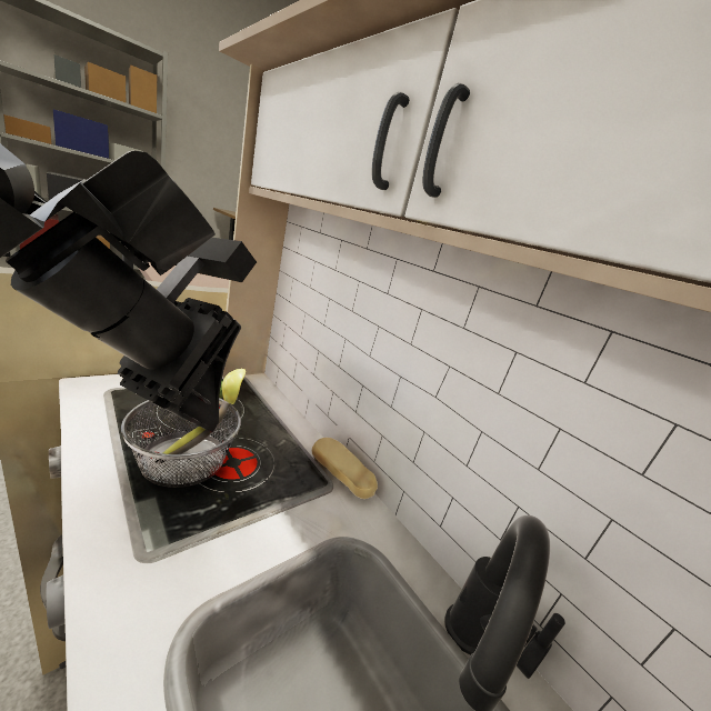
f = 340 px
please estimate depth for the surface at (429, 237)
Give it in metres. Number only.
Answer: 0.242
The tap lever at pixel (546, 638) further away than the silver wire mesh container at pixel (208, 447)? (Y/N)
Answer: N
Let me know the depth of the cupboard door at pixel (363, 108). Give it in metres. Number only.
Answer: 0.285
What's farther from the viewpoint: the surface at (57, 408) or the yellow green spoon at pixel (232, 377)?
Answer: surface at (57, 408)
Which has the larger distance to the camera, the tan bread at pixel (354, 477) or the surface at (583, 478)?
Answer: tan bread at pixel (354, 477)
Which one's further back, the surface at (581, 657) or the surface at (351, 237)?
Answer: surface at (351, 237)
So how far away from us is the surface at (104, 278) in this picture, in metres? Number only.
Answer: 0.229
